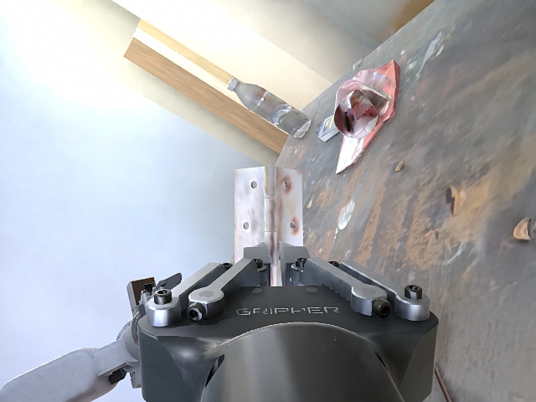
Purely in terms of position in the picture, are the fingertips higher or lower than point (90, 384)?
higher
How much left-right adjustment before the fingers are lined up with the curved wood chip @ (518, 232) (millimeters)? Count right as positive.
188
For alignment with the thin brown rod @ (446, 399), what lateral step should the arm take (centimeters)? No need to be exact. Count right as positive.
13
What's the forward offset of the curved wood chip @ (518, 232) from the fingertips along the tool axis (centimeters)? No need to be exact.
5
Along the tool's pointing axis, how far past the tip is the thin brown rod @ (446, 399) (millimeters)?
16
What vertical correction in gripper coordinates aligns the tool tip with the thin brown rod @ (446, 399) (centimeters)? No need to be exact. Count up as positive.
-12
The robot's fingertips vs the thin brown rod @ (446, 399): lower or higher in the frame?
higher
